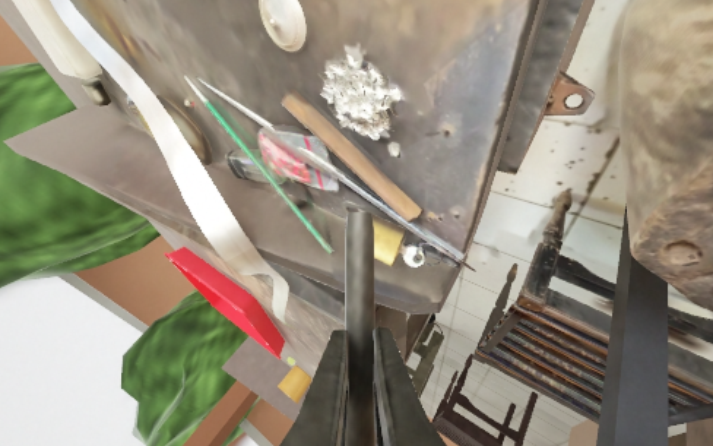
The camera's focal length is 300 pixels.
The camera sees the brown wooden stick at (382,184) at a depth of 16.5 cm.
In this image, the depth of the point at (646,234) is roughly 26.6 cm.
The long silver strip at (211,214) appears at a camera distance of 21.0 cm.
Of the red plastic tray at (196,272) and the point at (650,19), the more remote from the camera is the red plastic tray at (196,272).
